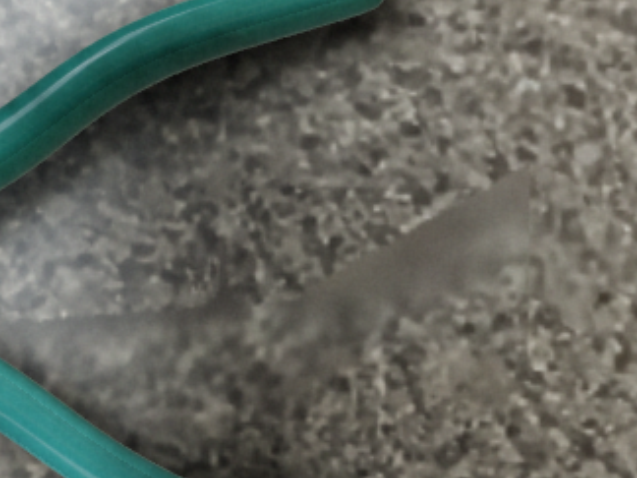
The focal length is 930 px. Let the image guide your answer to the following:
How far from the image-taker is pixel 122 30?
0.19 m

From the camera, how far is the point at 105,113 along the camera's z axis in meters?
0.20

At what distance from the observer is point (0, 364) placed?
19.4 cm

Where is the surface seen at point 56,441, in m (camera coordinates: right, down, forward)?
(-0.053, 0.041, 0.190)

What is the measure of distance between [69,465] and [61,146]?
6.7 cm

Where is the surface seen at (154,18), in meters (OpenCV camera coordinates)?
(-0.034, -0.046, 0.192)

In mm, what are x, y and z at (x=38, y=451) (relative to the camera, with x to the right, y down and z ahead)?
(-57, 43, 191)

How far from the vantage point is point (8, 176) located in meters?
0.20

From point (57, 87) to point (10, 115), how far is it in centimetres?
1.1

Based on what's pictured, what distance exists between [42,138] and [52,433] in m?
0.06

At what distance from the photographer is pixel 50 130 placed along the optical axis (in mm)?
194

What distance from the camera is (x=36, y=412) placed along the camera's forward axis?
19.1 centimetres

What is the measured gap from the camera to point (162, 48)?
7.55 inches

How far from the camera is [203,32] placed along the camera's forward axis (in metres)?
0.19

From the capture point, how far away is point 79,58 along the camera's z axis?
192mm

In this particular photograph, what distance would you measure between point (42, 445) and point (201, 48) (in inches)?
3.45
